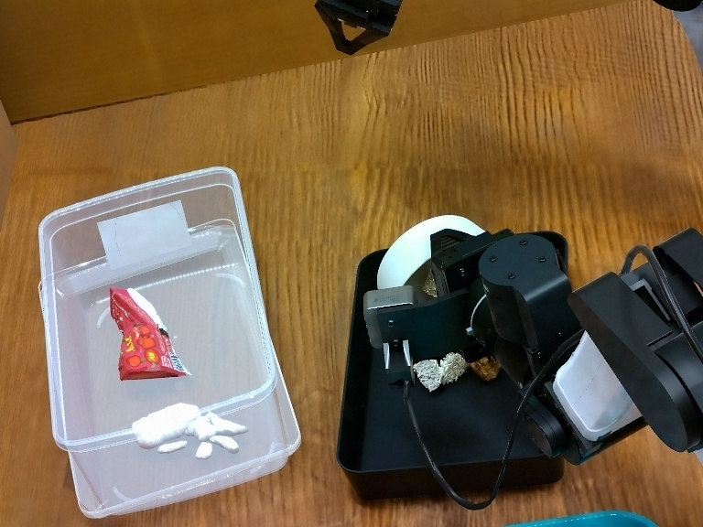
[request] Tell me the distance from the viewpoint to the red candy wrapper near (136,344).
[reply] Relative to the camera, the red candy wrapper near (136,344) sits at a depth of 1.87 m.
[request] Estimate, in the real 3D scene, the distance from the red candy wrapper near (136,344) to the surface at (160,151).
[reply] The estimated distance from the surface at (160,151) to the red candy wrapper near (136,344) is 0.34 m.
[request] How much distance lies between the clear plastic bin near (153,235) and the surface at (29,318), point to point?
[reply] A string stretched from the clear plastic bin near (153,235) to the surface at (29,318) would measure 0.15 m.
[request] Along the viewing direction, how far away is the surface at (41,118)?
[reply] The camera sees the surface at (41,118) at a depth of 2.25 m.
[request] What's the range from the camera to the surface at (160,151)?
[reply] The distance from the camera to the surface at (160,151) is 2.16 m.
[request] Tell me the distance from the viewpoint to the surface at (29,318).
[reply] Along the camera's viewing axis, the surface at (29,318) is 2.00 m out.
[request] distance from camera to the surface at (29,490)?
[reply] The surface at (29,490) has a depth from the camera of 1.83 m.
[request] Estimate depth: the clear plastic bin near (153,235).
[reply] From where the picture was taken, the clear plastic bin near (153,235) is about 1.96 m away.
